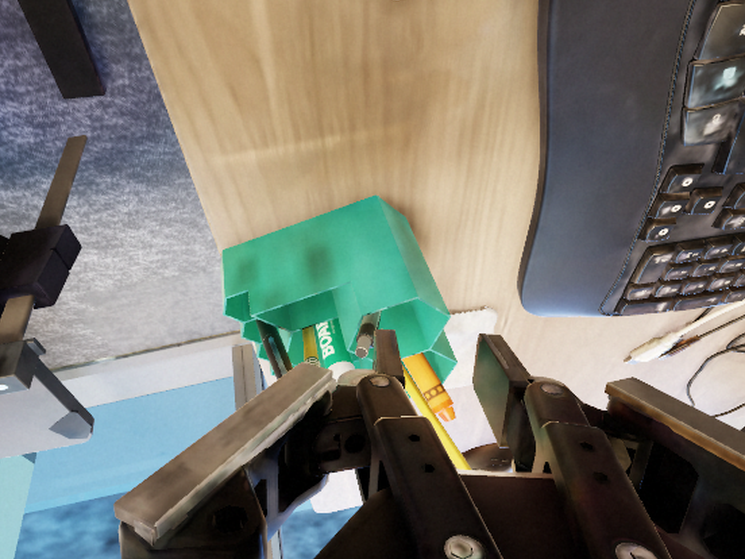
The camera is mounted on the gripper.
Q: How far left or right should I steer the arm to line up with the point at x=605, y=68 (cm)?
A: Right 9.4 cm.
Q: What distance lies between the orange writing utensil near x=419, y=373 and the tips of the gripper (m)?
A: 0.146 m.
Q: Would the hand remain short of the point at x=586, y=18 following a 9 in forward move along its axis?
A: No.
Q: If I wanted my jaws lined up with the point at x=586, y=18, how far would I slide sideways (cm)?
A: Right 7.5 cm.
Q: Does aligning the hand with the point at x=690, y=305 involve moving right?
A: Yes.
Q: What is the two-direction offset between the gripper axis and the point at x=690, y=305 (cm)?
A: Right 23.7 cm; down 5.6 cm.
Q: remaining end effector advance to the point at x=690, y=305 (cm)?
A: 21.4 cm.
